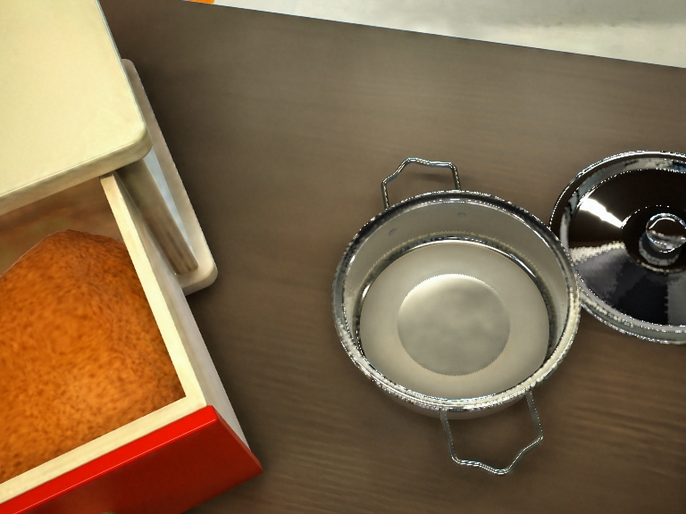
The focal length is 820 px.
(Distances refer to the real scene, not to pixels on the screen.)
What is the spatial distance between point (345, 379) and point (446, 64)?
18.1cm

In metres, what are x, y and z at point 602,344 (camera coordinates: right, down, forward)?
(0.109, 0.037, 0.345)

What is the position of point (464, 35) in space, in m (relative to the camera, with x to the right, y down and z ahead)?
(0.207, -0.378, 1.399)

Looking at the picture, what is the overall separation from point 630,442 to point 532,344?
2.13 inches

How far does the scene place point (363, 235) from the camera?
34.8 centimetres

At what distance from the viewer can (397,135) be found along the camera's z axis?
41.0 centimetres

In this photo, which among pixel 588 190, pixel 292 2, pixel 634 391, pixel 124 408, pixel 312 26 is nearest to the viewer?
pixel 124 408

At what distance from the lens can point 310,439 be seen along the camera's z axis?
0.34 metres

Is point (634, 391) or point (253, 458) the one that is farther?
point (634, 391)

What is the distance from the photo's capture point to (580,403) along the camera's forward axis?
1.093ft

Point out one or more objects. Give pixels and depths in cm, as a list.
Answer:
- silver pot [423, 335]: 35.4 cm

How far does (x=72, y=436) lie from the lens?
0.28m

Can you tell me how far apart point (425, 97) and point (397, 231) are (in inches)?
3.66

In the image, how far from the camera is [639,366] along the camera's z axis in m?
0.34

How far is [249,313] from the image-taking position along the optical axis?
369mm

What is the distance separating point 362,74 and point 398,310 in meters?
0.14

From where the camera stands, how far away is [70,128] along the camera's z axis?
29.0cm

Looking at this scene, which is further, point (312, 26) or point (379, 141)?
point (312, 26)
